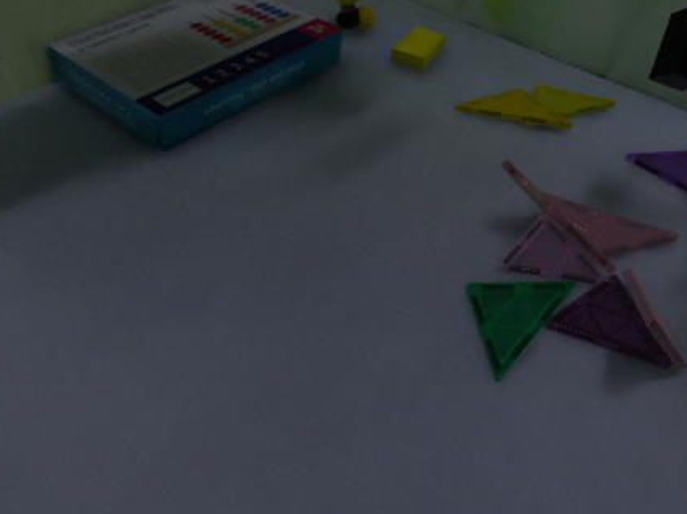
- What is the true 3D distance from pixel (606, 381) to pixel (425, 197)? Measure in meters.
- 0.179m.
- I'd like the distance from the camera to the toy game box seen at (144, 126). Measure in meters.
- 0.473m.
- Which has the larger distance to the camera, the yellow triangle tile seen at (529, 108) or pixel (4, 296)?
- The yellow triangle tile seen at (529, 108).
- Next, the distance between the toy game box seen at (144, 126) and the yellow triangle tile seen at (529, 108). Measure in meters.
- 0.335m.
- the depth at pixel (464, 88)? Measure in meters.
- 0.579m.
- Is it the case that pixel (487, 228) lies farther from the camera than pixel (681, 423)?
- Yep.
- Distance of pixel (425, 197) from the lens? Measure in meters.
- 0.458m.
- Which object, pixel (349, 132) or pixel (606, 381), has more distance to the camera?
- Pixel (349, 132).
